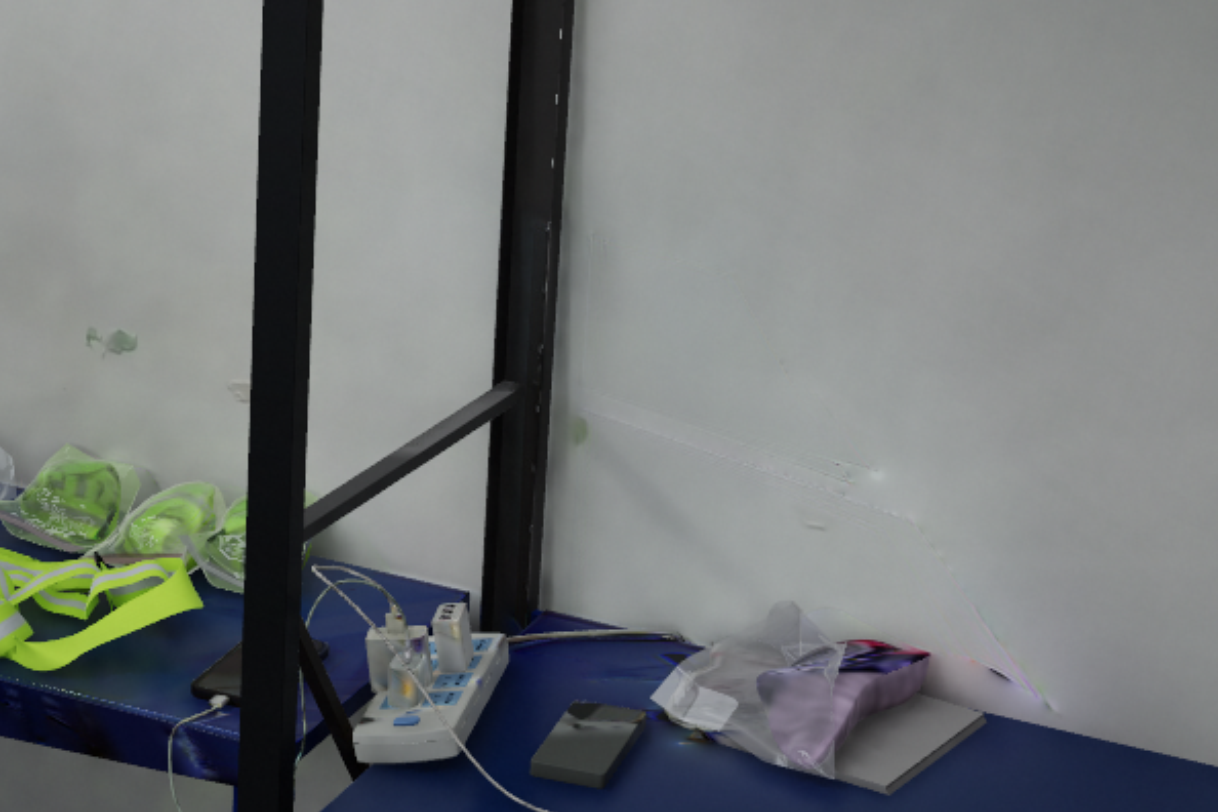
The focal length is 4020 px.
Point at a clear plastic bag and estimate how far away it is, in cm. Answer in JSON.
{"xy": [718, 696], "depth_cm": 368.8}
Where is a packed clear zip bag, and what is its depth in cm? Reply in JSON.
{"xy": [68, 519], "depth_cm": 397.3}
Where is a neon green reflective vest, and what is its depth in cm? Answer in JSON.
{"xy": [171, 583], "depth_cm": 375.5}
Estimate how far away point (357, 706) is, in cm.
373.0
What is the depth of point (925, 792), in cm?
360.1
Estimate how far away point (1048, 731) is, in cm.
373.4
